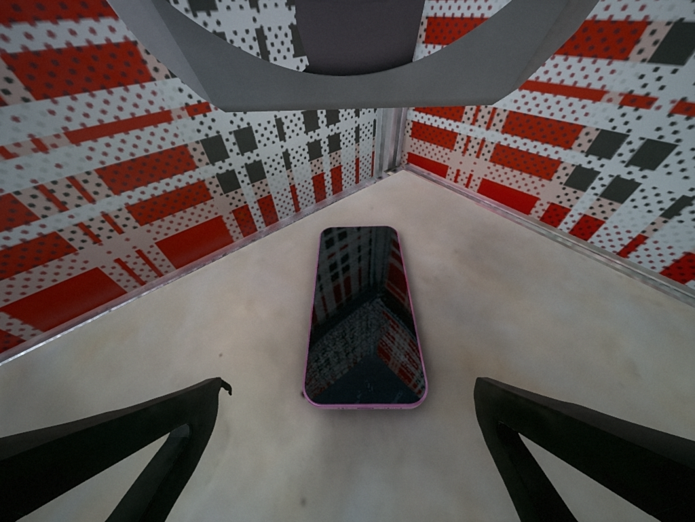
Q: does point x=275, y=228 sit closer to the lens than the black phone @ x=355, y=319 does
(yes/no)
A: no
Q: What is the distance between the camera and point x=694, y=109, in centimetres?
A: 17.8
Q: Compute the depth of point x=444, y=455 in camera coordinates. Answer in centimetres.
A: 12.4
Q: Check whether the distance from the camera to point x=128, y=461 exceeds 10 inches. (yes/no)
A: no
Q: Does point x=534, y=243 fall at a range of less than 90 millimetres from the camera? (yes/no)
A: no
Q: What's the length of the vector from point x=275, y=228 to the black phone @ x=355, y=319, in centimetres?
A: 19.4
